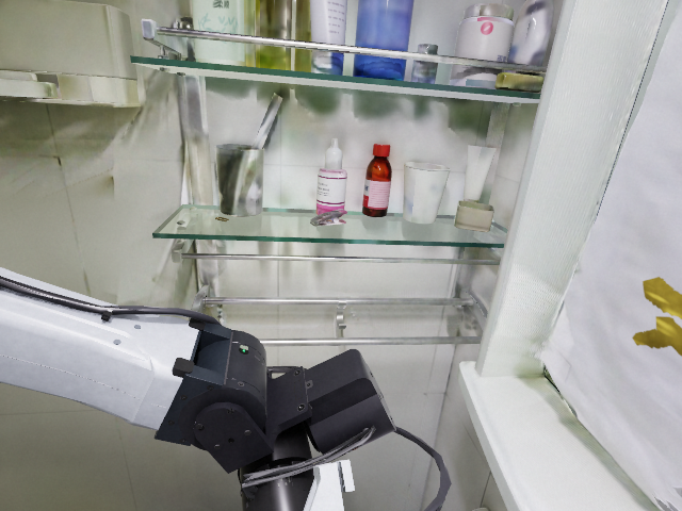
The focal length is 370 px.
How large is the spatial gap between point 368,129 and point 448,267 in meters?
0.282

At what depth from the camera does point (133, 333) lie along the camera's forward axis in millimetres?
234

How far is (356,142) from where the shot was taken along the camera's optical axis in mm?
557

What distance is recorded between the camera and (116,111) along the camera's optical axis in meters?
0.501

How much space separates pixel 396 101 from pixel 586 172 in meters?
0.278

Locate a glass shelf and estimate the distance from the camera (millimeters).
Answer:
(385,231), 499 millimeters

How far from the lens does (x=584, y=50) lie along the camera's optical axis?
326 millimetres

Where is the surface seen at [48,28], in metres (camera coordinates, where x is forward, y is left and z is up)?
(0.411, 0.327, 0.254)

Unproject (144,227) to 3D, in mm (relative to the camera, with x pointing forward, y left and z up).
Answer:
(564, 301, 43)

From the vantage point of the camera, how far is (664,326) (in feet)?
1.020

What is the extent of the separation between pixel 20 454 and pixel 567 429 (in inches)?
36.00

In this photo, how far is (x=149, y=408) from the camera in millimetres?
230

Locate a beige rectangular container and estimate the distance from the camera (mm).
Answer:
(474, 218), 523 mm

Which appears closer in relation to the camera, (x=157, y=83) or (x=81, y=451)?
(x=157, y=83)

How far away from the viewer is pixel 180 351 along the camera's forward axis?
0.241 meters

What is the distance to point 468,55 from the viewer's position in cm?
42.9

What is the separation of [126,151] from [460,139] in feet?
1.629

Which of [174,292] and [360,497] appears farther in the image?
[360,497]

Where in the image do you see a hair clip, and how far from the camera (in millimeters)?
(327, 215), 499 millimeters

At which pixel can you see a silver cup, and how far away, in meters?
(239, 178), 0.483 meters

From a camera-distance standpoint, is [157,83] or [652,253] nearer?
[652,253]
